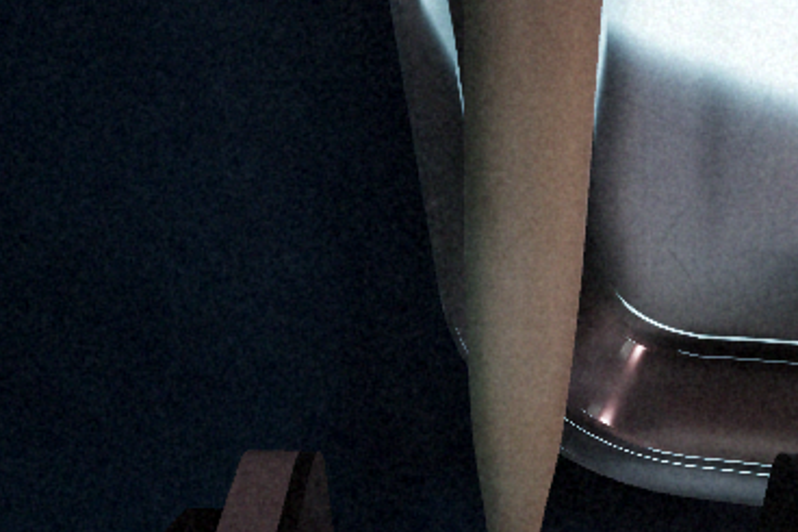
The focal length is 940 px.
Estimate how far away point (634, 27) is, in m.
0.13
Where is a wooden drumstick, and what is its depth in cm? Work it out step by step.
Location: (543, 220)
Edge pixels: (464, 288), (581, 288)
Size in pixels = 581 - 464 = 117 px
Physical size ~ 1.6 cm
Depth = focal length * physical size / size in pixels = 940 * 1.6 / 117 = 12.9 cm
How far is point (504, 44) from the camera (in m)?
0.11
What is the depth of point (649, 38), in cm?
13.1
